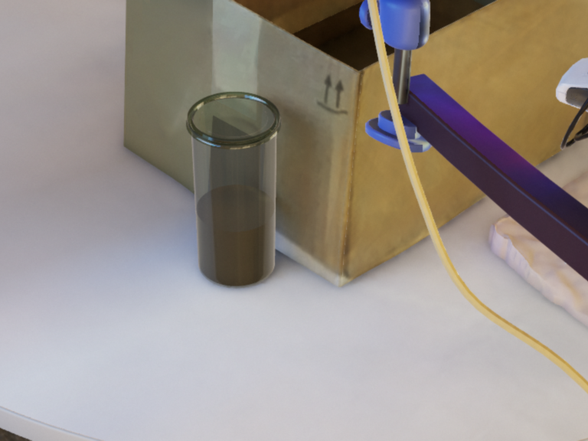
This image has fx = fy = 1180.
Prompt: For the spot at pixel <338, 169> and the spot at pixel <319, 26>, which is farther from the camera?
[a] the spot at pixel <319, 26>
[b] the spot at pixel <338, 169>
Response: [a] the spot at pixel <319, 26>

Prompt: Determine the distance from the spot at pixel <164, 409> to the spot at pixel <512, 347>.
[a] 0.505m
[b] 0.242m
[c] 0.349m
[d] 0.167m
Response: [c] 0.349m

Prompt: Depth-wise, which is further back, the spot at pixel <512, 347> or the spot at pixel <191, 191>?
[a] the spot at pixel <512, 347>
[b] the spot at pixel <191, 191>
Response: [b] the spot at pixel <191, 191>

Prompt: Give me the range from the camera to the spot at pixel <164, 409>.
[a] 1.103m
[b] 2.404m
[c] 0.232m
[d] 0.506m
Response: [a] 1.103m

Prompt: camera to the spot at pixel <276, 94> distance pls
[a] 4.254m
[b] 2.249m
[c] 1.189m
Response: [c] 1.189m

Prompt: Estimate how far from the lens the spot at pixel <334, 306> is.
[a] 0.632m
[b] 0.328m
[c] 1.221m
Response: [c] 1.221m

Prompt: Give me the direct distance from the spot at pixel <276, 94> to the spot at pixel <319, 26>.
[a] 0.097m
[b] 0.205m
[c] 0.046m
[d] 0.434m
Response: [d] 0.434m

